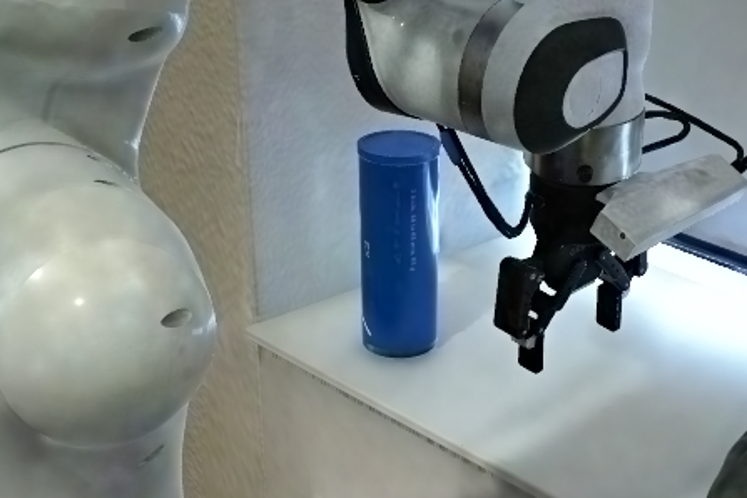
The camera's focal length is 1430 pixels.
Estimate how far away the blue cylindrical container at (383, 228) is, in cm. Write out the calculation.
Physical size ≈ 7.2 cm
Edges: (360, 256), (437, 256)
Apparent size = 437 - 360 = 77 px
Distance from the camera = focal length · physical size / apparent size = 1430 · 7.2 / 77 = 133.7 cm
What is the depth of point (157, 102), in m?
1.459
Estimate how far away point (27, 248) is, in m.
0.574
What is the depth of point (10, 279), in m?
0.569
